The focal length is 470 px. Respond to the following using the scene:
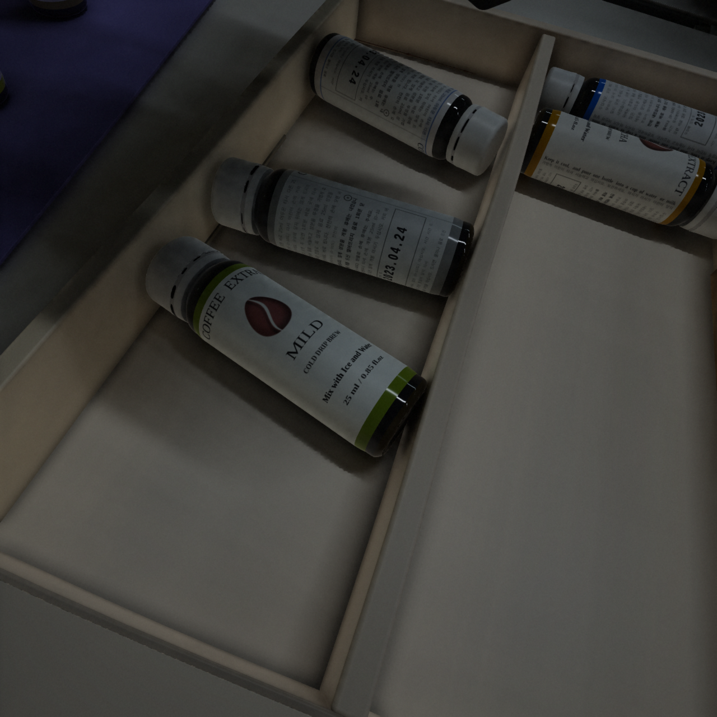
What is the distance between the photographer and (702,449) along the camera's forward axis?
0.440ft

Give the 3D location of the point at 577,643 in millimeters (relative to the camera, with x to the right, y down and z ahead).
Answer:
(50, 65, 107)

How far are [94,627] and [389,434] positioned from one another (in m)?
0.064

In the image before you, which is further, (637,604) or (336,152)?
(336,152)

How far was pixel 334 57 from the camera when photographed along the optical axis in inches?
6.97

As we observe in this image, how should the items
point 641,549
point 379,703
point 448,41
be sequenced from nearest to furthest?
point 379,703, point 641,549, point 448,41

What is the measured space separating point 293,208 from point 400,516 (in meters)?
0.091

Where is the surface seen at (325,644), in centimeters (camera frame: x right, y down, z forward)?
(-0.7, 6.2, 10.2)

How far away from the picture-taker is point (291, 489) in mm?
118

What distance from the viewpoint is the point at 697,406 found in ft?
0.463

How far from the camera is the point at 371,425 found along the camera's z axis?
0.107 meters

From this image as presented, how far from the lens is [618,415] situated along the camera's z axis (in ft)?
0.449

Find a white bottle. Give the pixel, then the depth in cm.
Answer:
[643,164], 16.2 cm

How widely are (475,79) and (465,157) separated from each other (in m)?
0.075

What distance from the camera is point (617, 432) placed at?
13.4 centimetres

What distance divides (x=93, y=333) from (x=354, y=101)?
0.129 m

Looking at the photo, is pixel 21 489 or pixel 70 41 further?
pixel 70 41

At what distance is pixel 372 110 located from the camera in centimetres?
17.8
